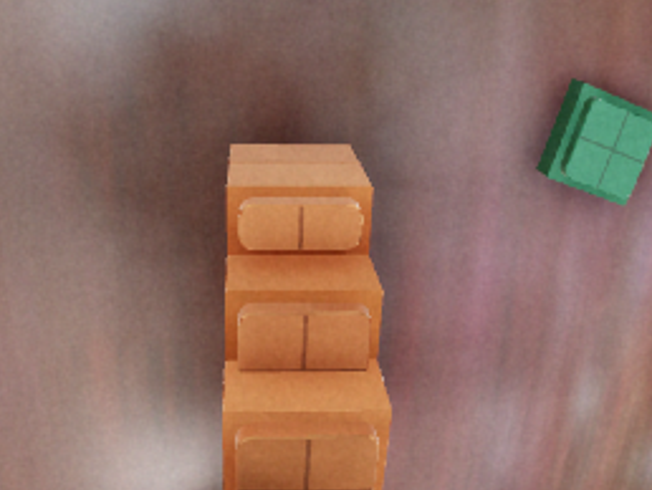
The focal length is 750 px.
nearest pick (the surface at (x=286, y=435), the surface at (x=112, y=327)) ... surface at (x=286, y=435)
depth to the surface at (x=567, y=21) (cm) ... 21.8
the orange brick seen at (x=339, y=425) z distance from camera (cm) ... 13.6
farthest of the surface at (x=337, y=173) and the surface at (x=130, y=16) ... surface at (x=130, y=16)
